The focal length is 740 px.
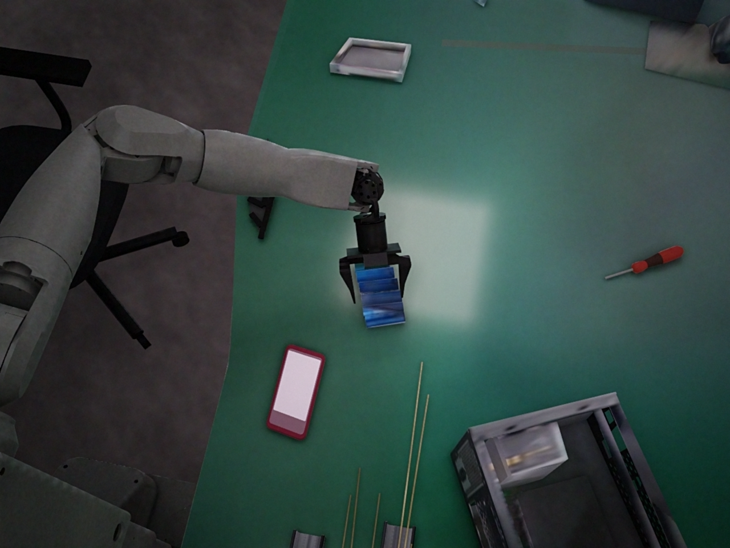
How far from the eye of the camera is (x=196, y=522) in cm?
136.3

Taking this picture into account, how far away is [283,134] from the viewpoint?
5.712ft

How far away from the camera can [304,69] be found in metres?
1.82

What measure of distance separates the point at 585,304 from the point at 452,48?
739 mm

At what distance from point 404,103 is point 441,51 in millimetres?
186

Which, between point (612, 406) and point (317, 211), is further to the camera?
point (317, 211)

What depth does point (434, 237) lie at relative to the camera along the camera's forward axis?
5.288 feet

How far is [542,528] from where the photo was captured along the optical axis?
1330 mm

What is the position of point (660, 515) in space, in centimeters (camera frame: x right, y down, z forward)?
(47.9, 39.2, 119.3)

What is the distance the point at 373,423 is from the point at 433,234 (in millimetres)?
439

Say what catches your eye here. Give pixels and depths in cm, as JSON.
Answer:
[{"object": "red screwdriver", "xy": [676, 252], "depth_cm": 155.3}, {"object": "smartphone", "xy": [300, 362], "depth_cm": 148.1}, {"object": "blue battery pack", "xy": [376, 280], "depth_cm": 154.7}, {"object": "shallow rectangular tray", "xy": [370, 55], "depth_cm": 183.2}, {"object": "open computer case", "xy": [519, 472], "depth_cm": 123.8}]

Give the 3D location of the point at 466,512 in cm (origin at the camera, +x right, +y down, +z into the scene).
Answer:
(18.8, 44.0, 136.0)

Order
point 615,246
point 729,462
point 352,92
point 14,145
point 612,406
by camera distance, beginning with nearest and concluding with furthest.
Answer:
point 612,406 → point 729,462 → point 615,246 → point 352,92 → point 14,145

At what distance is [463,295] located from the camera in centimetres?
155.0

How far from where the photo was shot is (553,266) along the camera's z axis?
1.57 meters

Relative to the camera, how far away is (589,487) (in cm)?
135.9

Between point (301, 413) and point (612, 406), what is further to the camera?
point (301, 413)

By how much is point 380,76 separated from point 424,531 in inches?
41.56
